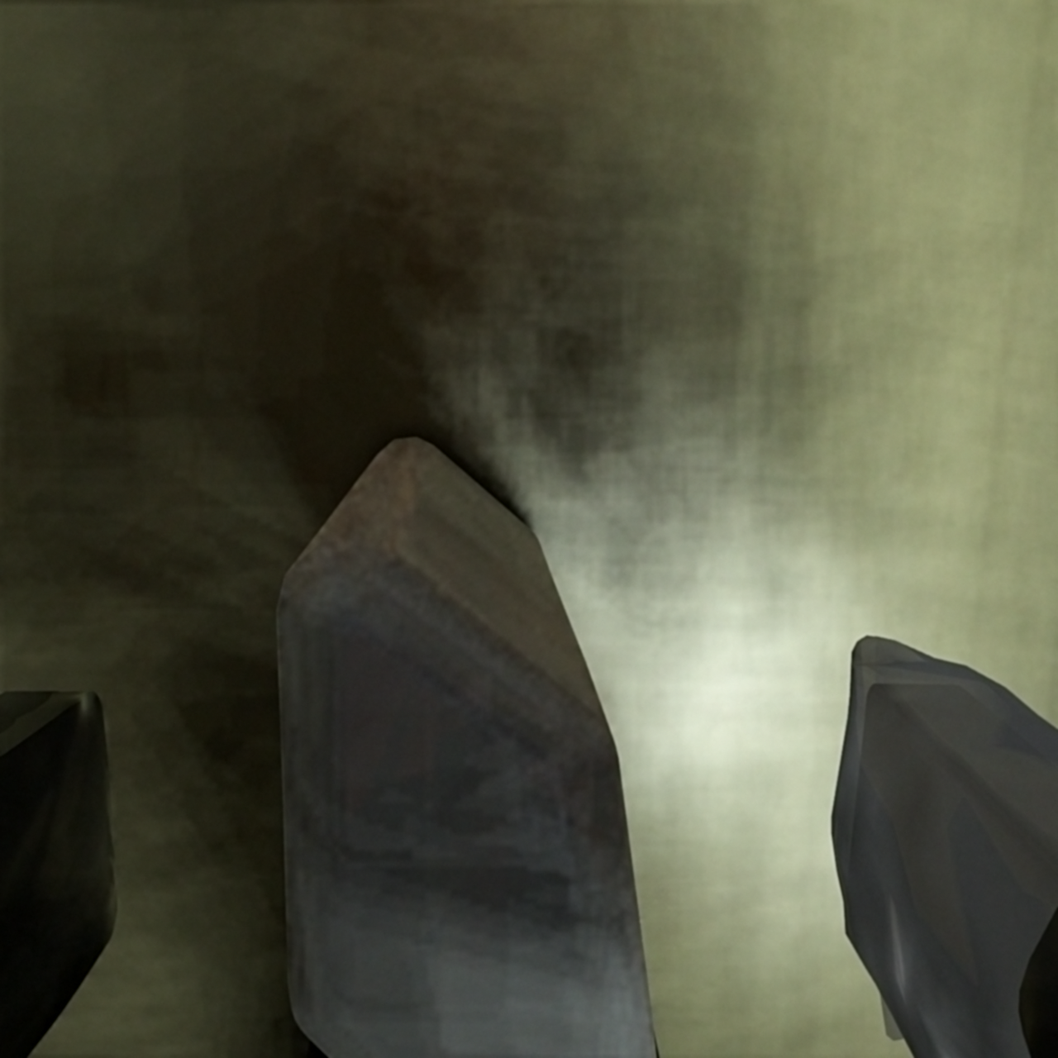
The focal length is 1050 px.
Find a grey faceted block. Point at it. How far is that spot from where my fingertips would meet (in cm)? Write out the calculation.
Where the fingertips would meet: at (484, 777), depth ~ 9.2 cm
Grey faceted block: at (427, 778), depth ~ 7.0 cm
Ahead = object depth - fingertip depth = 7.0 - 9.2 = -2.2 cm
Right of the fingertips ~ -0.3 cm
Down from the fingertips ~ -0.5 cm
Straight-line distance = sqrt(ahead**2 + right**2 + down**2) = sqrt((-2.2)**2 + (-0.3)**2 + (-0.5)**2) = 2.3 cm
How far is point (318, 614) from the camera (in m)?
0.07
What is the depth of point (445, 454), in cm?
14.8
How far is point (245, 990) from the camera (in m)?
0.16
